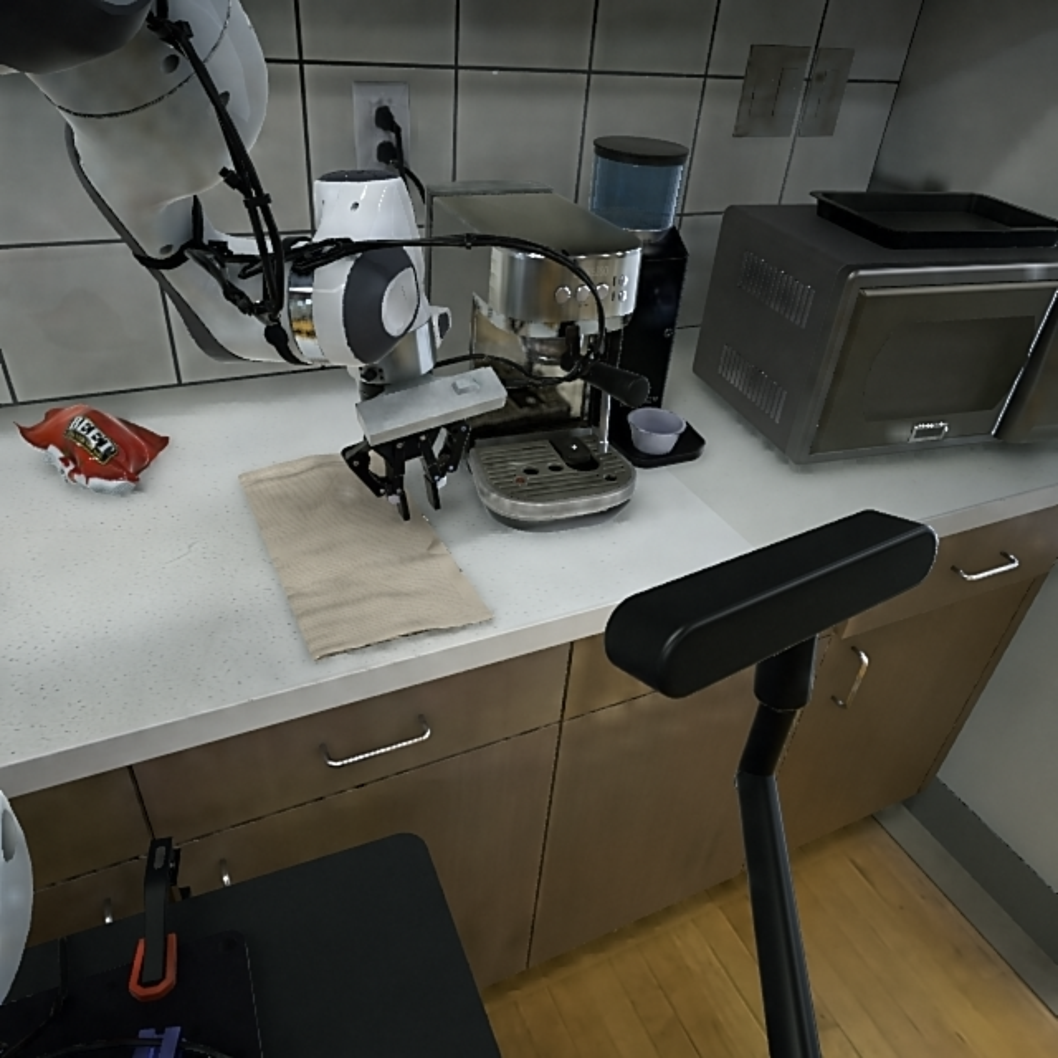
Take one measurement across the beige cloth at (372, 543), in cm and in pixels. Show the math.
True size ≈ 17.6 cm
Edge pixels: (281, 581), (428, 521)
Apparent size = √((428 - 281)² + (581 - 521)²) = 159 px
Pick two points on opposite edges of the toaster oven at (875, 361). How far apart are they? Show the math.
True size ≈ 27.1 cm
Edge pixels: (875, 243), (875, 455)
Apparent size = 455 - 243 = 212 px
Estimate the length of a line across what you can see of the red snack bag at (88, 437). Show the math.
True size ≈ 8.5 cm
Edge pixels: (70, 482), (99, 411)
Apparent size = √((99 - 70)² + (482 - 411)²) = 77 px
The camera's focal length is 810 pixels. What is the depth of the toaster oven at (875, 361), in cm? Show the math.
Distance from the camera = focal length × true size / apparent size = 810 × 27.1 / 212 = 103.5 cm
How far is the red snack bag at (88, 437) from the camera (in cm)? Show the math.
Distance from the camera = focal length × true size / apparent size = 810 × 8.5 / 77 = 89.4 cm
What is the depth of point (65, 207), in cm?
97.0
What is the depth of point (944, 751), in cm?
155.2
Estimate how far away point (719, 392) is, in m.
1.201
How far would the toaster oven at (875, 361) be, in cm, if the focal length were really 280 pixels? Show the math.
Distance from the camera = focal length × true size / apparent size = 280 × 27.1 / 212 = 35.8 cm
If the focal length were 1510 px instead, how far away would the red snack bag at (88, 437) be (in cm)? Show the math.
Distance from the camera = focal length × true size / apparent size = 1510 × 8.5 / 77 = 166.7 cm
